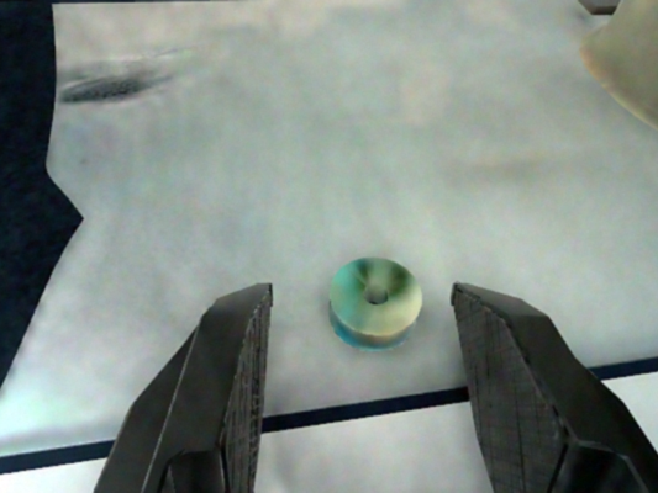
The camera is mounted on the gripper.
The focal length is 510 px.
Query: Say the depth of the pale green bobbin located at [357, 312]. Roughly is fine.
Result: It's about 11cm away.
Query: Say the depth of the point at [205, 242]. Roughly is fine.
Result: It's about 13cm away.
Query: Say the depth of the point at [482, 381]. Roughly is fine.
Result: It's about 9cm away.
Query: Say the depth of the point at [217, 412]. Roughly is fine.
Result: It's about 6cm away.
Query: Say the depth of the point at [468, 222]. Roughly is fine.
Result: It's about 14cm away.
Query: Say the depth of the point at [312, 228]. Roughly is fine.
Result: It's about 13cm away.
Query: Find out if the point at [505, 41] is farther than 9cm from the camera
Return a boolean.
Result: true
